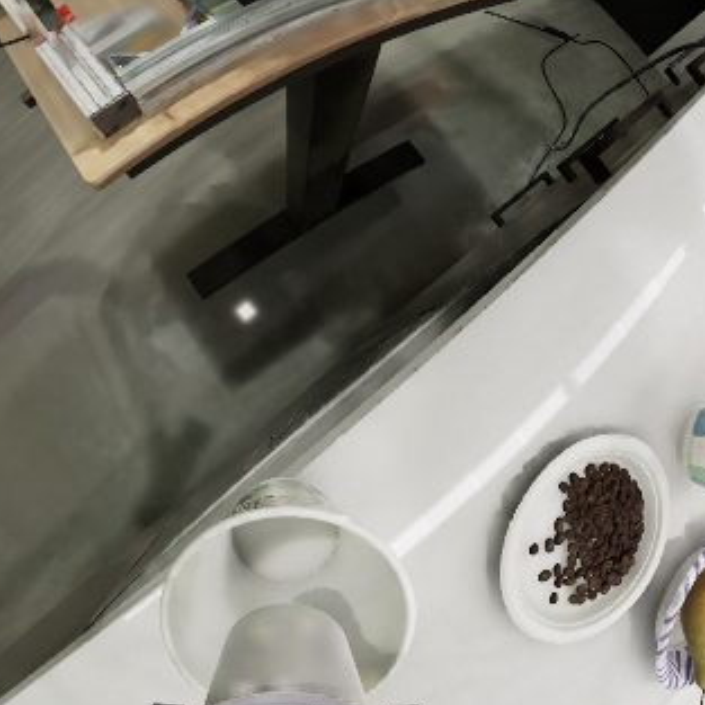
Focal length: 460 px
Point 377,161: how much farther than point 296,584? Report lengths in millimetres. 796 millimetres
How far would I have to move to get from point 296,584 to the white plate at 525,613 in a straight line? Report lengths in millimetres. 153 millimetres
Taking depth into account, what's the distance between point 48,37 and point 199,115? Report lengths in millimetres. 183 millimetres
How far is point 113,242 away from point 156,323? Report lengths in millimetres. 255 millimetres
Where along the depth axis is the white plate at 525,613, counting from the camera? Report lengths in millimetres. 251 millimetres
